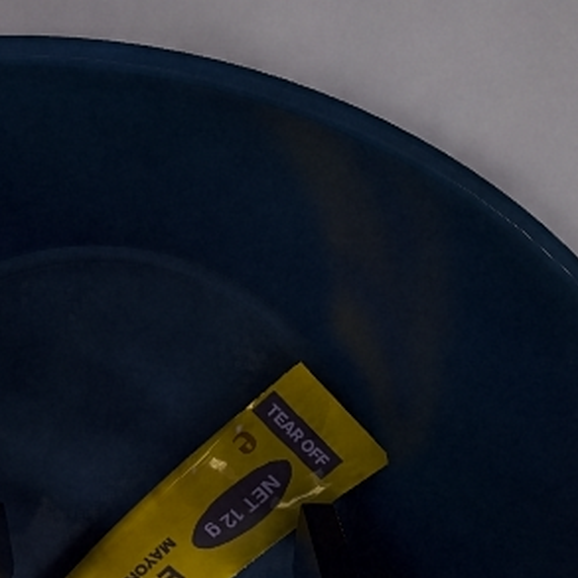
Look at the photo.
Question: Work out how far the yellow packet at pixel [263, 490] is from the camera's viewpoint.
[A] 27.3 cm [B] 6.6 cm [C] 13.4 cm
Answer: C

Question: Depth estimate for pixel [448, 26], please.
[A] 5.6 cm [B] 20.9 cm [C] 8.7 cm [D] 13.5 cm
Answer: D

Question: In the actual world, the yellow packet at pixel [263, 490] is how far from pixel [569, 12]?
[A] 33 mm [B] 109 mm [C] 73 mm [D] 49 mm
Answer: B

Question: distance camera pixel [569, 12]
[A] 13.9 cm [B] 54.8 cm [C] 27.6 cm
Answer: A

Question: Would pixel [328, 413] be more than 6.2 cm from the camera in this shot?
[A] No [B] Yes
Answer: B

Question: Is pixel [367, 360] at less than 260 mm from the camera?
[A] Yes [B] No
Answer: A

